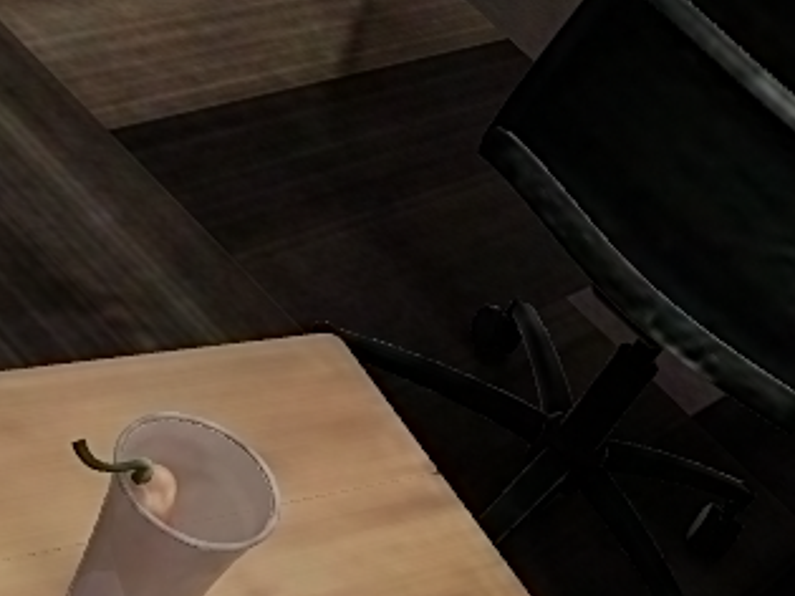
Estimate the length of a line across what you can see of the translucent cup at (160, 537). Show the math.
Actual span ≈ 8.5 cm
Endpoints: (108, 487), (211, 586)
Span in the image = √((211 − 108)² + (586 − 487)²) = 143 px
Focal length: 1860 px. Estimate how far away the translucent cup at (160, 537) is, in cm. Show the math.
Depth = focal length × actual span / span in the image = 1860 × 8.5 / 143 = 110.6 cm
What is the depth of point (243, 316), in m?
2.31
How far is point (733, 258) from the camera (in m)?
1.73
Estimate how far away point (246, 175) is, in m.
2.54
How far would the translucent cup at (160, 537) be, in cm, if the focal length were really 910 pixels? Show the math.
Depth = focal length × actual span / span in the image = 910 × 8.5 / 143 = 54.1 cm
